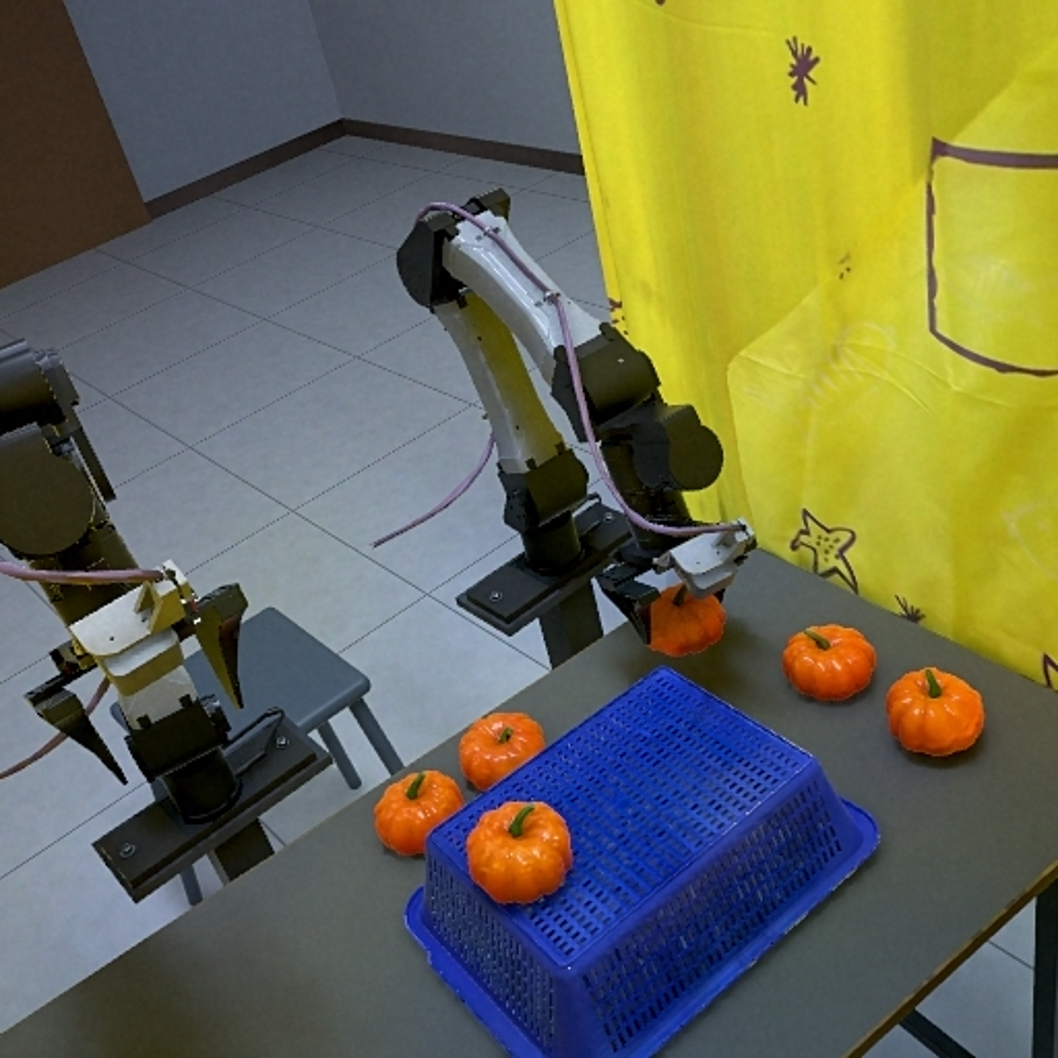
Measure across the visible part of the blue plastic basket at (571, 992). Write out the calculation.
Actual span ~ 32.7 cm
Edge pixels: (469, 1008), (774, 733)
Apparent span = sqrt((774 - 469)**2 + (1008 - 733)**2) = 411 px
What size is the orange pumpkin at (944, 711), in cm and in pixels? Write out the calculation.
Actual span ~ 7.9 cm
Edge pixels: (887, 711), (983, 711)
Apparent span = 983 - 887 = 96 px
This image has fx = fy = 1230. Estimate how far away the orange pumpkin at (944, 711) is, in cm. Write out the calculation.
Distance = focal length * actual span / apparent span = 1230 * 7.9 / 96 = 101.2 cm
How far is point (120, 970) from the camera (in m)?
1.074
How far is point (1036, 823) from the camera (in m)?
0.996
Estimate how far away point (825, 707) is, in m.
1.152
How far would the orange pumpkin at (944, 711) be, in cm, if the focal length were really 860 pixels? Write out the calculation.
Distance = focal length * actual span / apparent span = 860 * 7.9 / 96 = 70.8 cm
